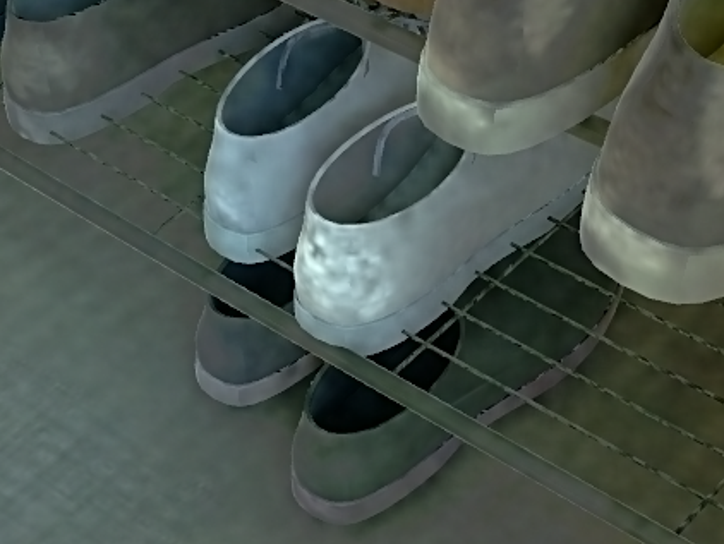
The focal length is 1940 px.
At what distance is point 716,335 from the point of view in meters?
1.12

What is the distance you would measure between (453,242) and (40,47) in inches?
10.26

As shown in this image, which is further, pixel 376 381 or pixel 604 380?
pixel 604 380

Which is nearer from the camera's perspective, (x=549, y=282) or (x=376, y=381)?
(x=376, y=381)

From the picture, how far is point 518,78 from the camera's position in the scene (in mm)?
697

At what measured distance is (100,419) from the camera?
3.537ft

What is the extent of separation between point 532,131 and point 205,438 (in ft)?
1.34

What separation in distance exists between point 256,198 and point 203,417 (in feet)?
0.52

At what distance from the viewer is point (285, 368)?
42.04 inches

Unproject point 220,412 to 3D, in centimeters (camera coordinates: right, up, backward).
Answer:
(-7.9, -7.9, -108.0)

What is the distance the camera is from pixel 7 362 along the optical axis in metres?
1.11

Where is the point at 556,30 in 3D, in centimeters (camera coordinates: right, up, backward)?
(6.9, 8.6, -69.2)

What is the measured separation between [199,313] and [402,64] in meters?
0.21

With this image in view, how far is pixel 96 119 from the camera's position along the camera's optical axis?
108.2cm

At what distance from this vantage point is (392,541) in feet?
3.32

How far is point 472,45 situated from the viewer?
695 mm

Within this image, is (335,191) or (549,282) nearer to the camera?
(335,191)
